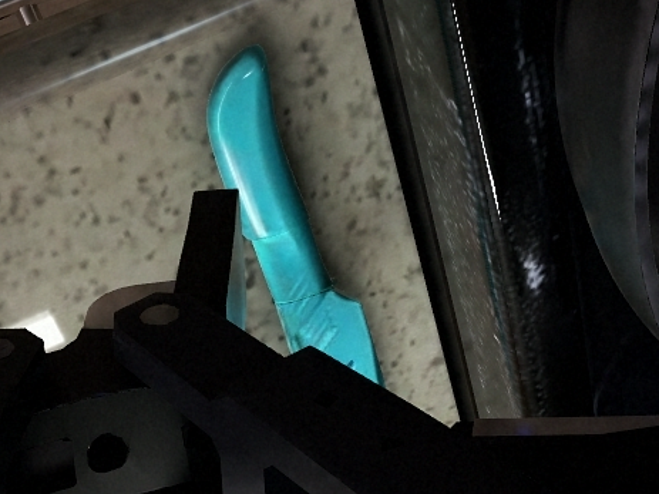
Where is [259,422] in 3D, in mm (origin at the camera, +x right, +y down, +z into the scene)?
(-7, 16, 91)

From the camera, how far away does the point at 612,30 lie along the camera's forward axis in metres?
0.206

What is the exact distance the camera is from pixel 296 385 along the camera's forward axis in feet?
0.308

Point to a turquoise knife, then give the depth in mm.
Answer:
(299, 262), 325 mm

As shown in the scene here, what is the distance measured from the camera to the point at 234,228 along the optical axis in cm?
14.1

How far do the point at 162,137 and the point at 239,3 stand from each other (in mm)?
47

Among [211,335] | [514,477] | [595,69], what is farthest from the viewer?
[595,69]

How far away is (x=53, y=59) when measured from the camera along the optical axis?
10.86 inches

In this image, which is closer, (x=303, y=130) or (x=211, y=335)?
(x=211, y=335)

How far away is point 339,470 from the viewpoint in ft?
0.273

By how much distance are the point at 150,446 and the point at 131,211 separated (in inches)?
7.75

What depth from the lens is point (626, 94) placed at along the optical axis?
0.204 m

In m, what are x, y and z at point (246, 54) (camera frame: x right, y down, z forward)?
(-0.024, -0.056, 0.284)

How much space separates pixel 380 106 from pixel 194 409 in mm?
231

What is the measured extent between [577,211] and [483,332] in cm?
5.5

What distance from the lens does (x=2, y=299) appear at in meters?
0.300

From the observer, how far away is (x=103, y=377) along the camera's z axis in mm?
113
